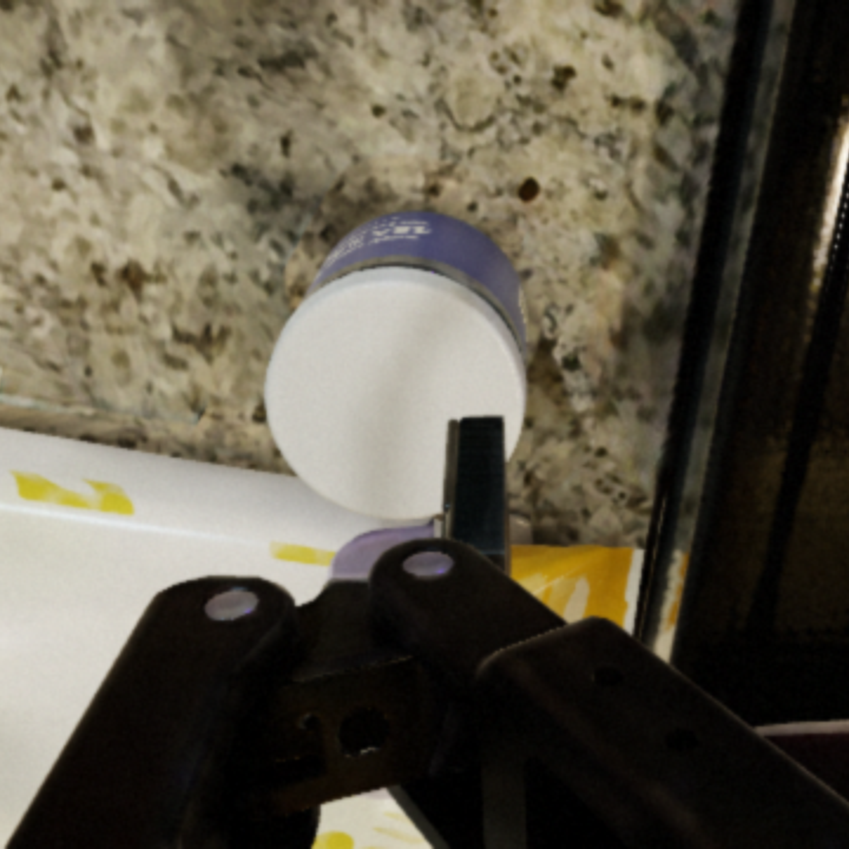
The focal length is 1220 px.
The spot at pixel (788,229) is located 6.0 inches from the end effector's fingertips.
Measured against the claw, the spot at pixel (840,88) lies right.
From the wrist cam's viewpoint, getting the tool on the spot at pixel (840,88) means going up.
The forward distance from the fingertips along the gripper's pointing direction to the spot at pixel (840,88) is 5.9 inches.
